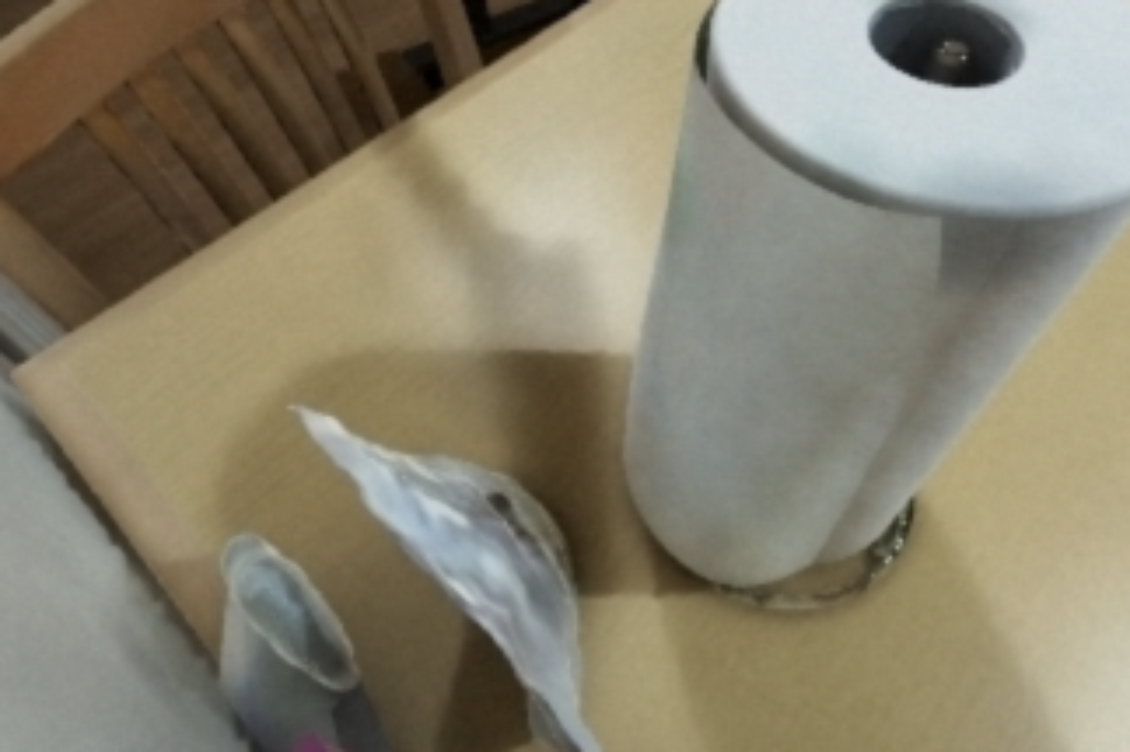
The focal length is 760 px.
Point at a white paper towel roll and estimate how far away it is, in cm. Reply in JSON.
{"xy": [848, 281], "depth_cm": 20.4}
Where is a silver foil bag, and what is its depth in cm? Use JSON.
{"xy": [463, 519], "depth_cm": 29.8}
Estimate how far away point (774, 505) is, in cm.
31.3
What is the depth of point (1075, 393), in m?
0.471
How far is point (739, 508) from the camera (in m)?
0.323
